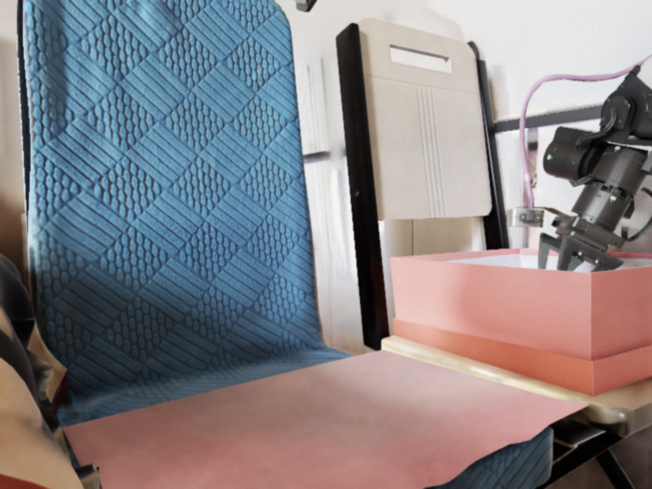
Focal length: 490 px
| closer to camera (the surface at (x=206, y=108) vs the pink shoe box lid at pixel (x=583, y=372)) | pink shoe box lid at pixel (x=583, y=372) |
| the surface at (x=396, y=409) distance from lens (cm) | 46 |
| measured depth of the surface at (x=334, y=292) (cm) | 154 |
| more distant: the surface at (x=347, y=144) or the surface at (x=135, y=181) | surface at (x=347, y=144) |
